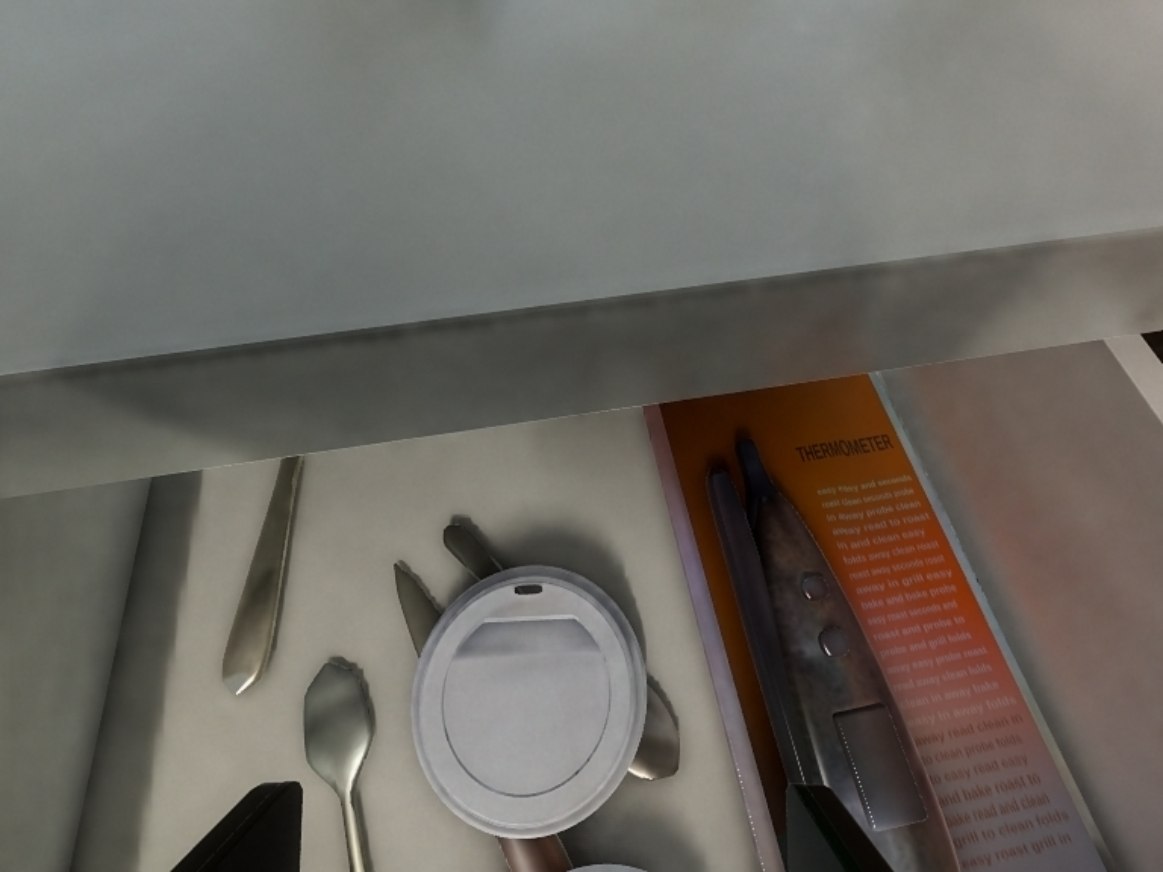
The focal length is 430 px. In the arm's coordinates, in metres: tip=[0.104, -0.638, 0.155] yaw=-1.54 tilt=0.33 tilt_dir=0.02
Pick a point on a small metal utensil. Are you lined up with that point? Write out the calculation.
Small metal utensil: pixel (339, 692)
Spot straight below the gripper: (564, 698)
Gap right in the picture: about -0.093 m
Gap up in the picture: about -0.002 m
Picture right, in the arm's axes = (cos(yaw), sin(yaw)) = (cos(-1.54), sin(-1.54)) = (0.031, -1.000)
Picture up, in the arm's axes = (-sin(yaw), cos(yaw)) = (1.000, 0.031)
Move = gap right * picture right + gap up * picture up = -0.093 * (0.031, -1.000) + (-0.002) * (1.000, 0.031) = (-0.005, 0.093) m
New position = tip + move = (0.104, -0.638) + (-0.005, 0.093) = (0.099, -0.545) m
Length of the move = sqrt((-0.005)^2 + 0.093^2) = 0.093 m
Lined up (within 0.02 m)? 0.093 >= 0.02, so no
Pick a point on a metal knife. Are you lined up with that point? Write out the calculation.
Metal knife: pixel (261, 582)
Spot straight below the gripper: (564, 698)
Gap right in the picture: about -0.136 m
Gap up in the picture: about 0.041 m
Picture right, in the arm's axes = (cos(yaw), sin(yaw)) = (cos(-1.54), sin(-1.54)) = (0.031, -1.000)
Picture up, in the arm's axes = (-sin(yaw), cos(yaw)) = (1.000, 0.031)
Move = gap right * picture right + gap up * picture up = -0.136 * (0.031, -1.000) + 0.041 * (1.000, 0.031) = (0.037, 0.137) m
New position = tip + move = (0.104, -0.638) + (0.037, 0.137) = (0.141, -0.501) m
Length of the move = sqrt(0.037^2 + 0.137^2) = 0.142 m
Lined up (within 0.02 m)? 0.142 >= 0.02, so no
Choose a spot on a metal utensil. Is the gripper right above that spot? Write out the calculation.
Metal utensil: pixel (656, 748)
Spot straight below the gripper: (564, 698)
Gap right in the picture: about 0.034 m
Gap up in the picture: about -0.020 m
Picture right, in the arm's axes = (cos(yaw), sin(yaw)) = (cos(-1.54), sin(-1.54)) = (0.031, -1.000)
Picture up, in the arm's axes = (-sin(yaw), cos(yaw)) = (1.000, 0.031)
Move = gap right * picture right + gap up * picture up = 0.034 * (0.031, -1.000) + (-0.020) * (1.000, 0.031) = (-0.019, -0.035) m
New position = tip + move = (0.104, -0.638) + (-0.019, -0.035) = (0.085, -0.673) m
Length of the move = sqrt((-0.019)^2 + (-0.035)^2) = 0.040 m
Lined up (within 0.02 m)? 0.040 >= 0.02, so no
